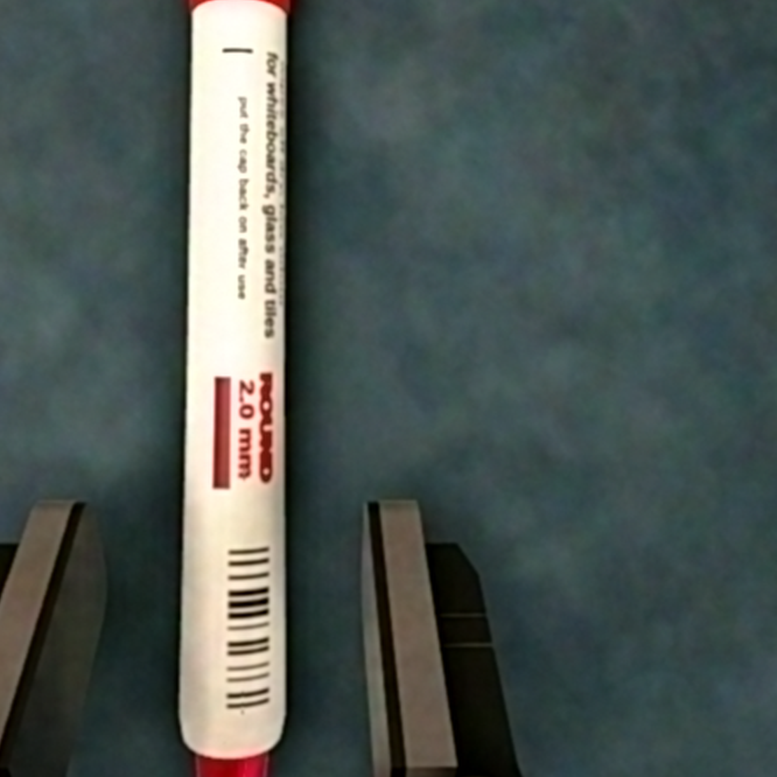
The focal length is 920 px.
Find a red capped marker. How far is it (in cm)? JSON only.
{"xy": [224, 566], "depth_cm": 13.0}
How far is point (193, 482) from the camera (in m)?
0.13
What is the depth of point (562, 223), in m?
0.15
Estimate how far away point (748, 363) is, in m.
0.15
